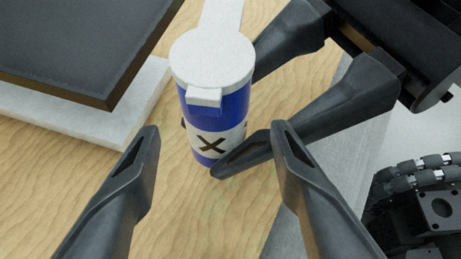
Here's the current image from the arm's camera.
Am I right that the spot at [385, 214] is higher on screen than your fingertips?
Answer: No.
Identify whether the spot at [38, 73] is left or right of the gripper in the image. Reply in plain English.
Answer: With respect to the fingers, the spot at [38, 73] is located on the left.
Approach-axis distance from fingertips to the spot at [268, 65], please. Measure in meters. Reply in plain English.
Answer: The forward offset of the spot at [268, 65] from the gripper's fingertips along the approach axis is 0.048 meters.
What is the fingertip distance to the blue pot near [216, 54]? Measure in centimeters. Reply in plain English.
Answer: The straight-line distance between the gripper tips and the blue pot near [216, 54] is 2.2 centimeters.
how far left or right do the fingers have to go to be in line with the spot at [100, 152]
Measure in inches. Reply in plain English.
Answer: Relative to the jaws, the side-to-side position of the spot at [100, 152] is 3.0 inches to the left.
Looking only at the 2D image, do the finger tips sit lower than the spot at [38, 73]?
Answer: Yes.
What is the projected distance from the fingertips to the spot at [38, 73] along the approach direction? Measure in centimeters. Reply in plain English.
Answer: Counting only the direction the gripper points, the spot at [38, 73] is ahead of the jaw tips by 4.8 centimeters.
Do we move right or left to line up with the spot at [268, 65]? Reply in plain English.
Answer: The lateral correction needed for the spot at [268, 65] is to the right.
